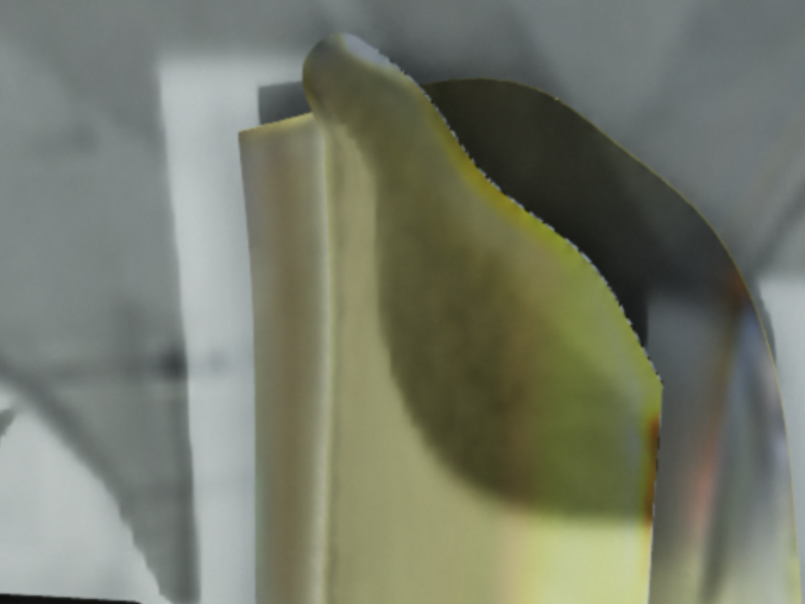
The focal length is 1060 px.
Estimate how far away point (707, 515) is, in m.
0.094
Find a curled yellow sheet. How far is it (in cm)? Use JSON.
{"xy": [560, 540], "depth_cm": 8.1}
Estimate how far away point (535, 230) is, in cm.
7.6
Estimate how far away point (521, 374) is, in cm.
8.0
